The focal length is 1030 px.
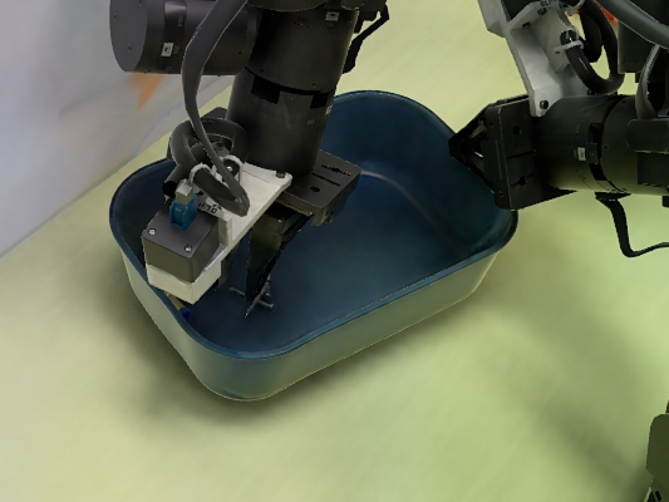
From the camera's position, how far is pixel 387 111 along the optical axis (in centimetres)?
75.3

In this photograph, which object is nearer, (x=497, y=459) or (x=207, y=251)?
(x=207, y=251)

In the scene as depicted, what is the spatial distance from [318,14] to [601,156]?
0.180m

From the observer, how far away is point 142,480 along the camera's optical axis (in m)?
0.594

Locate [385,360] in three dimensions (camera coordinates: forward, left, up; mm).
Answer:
(671, -33, -71)

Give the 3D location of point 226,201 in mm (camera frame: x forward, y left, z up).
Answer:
(501, 52, 24)

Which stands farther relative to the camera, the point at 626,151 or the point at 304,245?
the point at 304,245

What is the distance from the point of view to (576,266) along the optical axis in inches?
29.45

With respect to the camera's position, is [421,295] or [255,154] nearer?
[255,154]

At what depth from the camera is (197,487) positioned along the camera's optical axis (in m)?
0.595

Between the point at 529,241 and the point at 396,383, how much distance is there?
170 millimetres

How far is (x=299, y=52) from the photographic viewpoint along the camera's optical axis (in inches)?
21.23

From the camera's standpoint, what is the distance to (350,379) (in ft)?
2.159

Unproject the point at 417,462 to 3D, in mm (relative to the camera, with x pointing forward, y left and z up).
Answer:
(623, -50, -127)

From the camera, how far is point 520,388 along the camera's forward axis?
0.669m

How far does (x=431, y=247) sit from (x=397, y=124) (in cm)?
9.5

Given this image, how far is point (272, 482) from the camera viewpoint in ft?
1.977

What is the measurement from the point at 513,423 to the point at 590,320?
4.30 inches

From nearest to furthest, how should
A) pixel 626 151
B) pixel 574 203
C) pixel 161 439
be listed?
pixel 626 151 < pixel 161 439 < pixel 574 203

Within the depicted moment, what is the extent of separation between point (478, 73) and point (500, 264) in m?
0.219

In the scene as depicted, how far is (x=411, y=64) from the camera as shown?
34.88 inches

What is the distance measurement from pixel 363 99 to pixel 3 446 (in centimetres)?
34.3

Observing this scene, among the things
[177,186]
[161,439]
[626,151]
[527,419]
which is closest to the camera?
[177,186]
